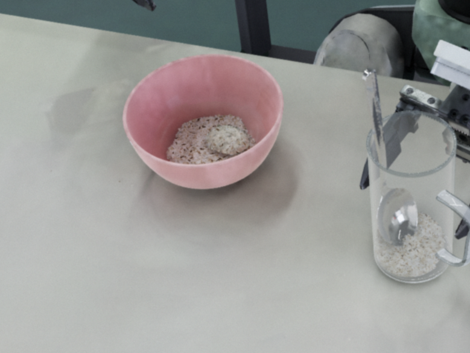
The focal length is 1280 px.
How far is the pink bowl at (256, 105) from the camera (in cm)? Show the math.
Physical size ~ 13.2 cm
Edge pixels: (123, 121), (281, 121)
Size in pixels = 281 - 123 = 158 px
Distance = focal length * physical size / size in pixels = 1280 * 13.2 / 158 = 106.9 cm
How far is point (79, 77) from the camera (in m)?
1.184
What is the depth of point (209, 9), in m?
2.455
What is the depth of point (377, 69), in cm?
130.5
